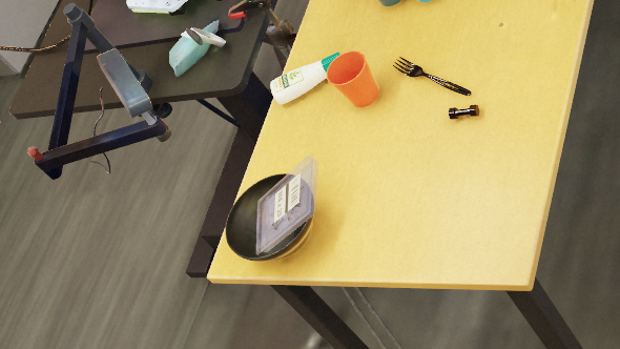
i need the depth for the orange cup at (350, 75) approx. 2.01 metres
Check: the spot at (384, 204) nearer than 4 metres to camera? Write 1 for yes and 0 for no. 1
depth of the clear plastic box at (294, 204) approx. 1.81 metres
